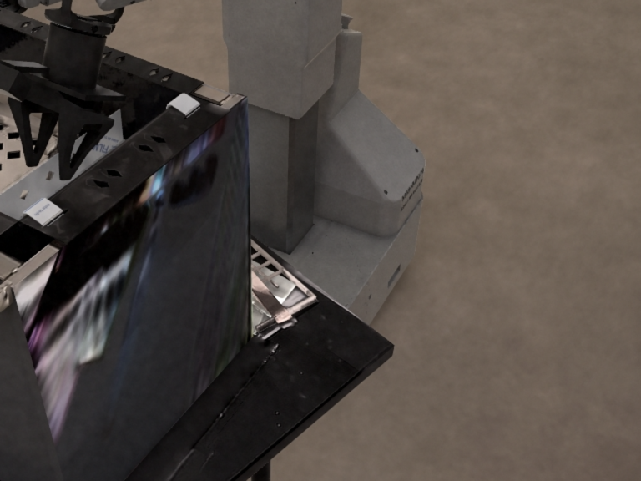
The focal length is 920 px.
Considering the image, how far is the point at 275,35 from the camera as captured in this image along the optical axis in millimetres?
1714

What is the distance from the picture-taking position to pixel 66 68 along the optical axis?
0.925 meters

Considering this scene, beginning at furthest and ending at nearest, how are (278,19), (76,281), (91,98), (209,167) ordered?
(278,19) > (209,167) > (91,98) > (76,281)

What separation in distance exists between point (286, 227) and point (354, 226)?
19.2 centimetres

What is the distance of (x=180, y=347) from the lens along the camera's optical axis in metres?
1.078

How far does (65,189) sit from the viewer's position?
0.865 metres

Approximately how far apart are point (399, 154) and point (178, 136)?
4.149 feet

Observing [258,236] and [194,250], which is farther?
[258,236]

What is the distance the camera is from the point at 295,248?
82.77 inches

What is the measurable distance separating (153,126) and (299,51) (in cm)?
81.0

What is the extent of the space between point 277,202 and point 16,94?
3.780ft

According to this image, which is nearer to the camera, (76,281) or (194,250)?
(76,281)

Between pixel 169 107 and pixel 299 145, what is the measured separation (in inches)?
37.32

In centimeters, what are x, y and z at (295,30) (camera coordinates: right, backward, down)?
(-4.6, -168.6, -38.3)

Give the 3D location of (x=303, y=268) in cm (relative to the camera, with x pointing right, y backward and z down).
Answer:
(-3.8, -205.0, 6.2)

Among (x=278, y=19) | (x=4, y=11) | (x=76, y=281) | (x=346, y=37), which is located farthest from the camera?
(x=346, y=37)

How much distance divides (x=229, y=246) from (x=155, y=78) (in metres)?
0.214

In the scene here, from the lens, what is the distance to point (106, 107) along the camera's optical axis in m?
1.077

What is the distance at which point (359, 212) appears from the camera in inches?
83.38

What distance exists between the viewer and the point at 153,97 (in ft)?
3.357

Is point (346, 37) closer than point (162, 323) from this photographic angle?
No

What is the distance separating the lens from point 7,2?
1432 millimetres

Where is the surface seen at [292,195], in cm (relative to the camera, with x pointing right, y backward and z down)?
(-6.0, -198.1, -9.6)
